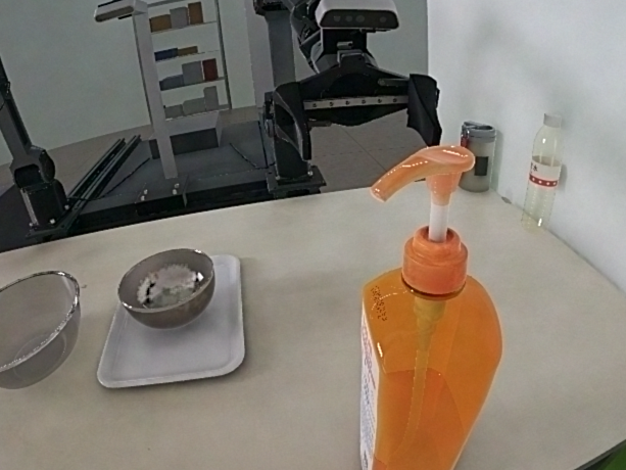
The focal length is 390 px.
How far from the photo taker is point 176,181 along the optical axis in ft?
3.077

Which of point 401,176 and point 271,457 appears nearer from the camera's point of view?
point 401,176

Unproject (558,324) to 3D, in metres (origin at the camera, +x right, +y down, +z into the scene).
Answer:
(0.330, 0.116, 0.443)

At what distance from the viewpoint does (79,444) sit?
0.334 meters

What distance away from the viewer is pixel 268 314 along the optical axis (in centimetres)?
51.7

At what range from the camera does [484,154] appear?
0.759m

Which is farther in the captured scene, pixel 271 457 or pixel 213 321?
pixel 213 321

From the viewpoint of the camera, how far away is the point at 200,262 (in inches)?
21.16

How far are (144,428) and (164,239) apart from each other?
431 mm

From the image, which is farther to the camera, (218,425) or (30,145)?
(30,145)

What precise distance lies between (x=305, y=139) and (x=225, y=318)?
31.2 centimetres

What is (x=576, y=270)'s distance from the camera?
0.538m

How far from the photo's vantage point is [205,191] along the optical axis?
90.0 centimetres

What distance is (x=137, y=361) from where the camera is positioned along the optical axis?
44.4 cm

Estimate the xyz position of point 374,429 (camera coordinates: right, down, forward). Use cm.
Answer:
(4.1, 12.8, 23.2)

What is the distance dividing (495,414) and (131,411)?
40.2 centimetres

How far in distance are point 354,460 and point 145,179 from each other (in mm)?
977

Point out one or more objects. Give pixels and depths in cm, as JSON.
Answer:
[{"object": "water bottle", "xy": [549, 168], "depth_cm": 57.0}, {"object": "small shiny bowl", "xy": [157, 293], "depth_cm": 53.1}, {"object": "orange soap bottle", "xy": [417, 389], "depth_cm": 18.6}, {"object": "large transparent grey bowl", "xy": [30, 343], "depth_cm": 47.5}]
